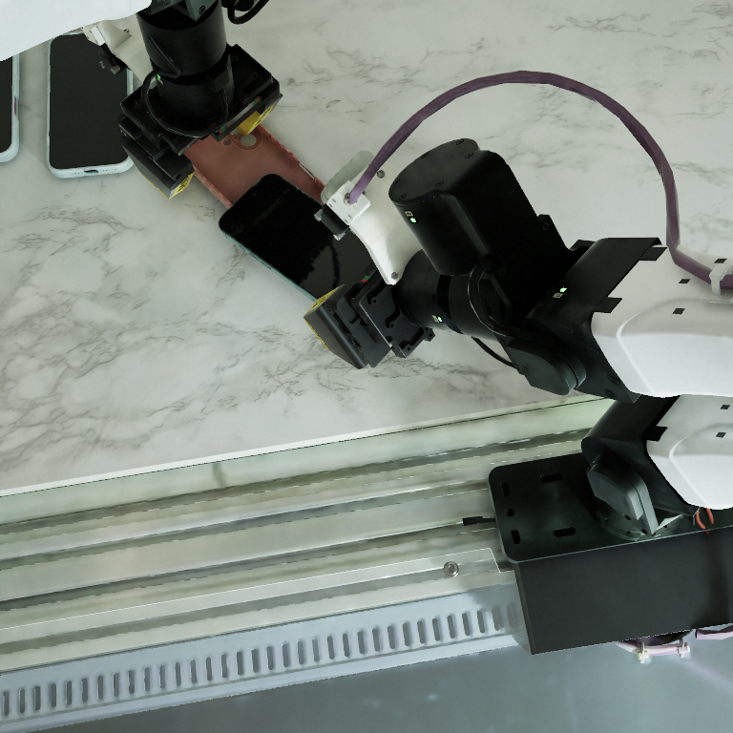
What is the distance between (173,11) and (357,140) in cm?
24.1

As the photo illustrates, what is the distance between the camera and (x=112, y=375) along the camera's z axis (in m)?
0.68

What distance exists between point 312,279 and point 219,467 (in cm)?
16.6

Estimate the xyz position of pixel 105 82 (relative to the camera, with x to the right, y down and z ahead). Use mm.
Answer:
(-236, -256, 762)

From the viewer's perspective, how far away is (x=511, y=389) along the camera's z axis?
2.195 feet

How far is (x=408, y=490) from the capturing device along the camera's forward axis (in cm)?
64.1

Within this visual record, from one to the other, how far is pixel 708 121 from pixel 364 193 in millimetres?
385

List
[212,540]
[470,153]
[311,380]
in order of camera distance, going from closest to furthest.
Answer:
[470,153], [212,540], [311,380]

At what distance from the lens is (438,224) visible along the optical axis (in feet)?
1.53

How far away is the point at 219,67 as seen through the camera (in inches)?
23.52

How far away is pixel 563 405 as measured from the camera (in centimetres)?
69.2

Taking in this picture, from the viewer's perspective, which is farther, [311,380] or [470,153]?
[311,380]

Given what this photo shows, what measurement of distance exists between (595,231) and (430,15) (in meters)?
0.27

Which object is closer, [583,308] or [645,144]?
[583,308]

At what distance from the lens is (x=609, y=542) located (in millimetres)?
597

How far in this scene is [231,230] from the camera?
69.2 centimetres

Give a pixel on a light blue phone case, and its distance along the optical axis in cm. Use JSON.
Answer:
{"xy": [103, 170], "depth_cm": 73.6}

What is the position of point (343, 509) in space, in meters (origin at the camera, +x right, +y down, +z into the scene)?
(-0.018, 0.109, 0.645)
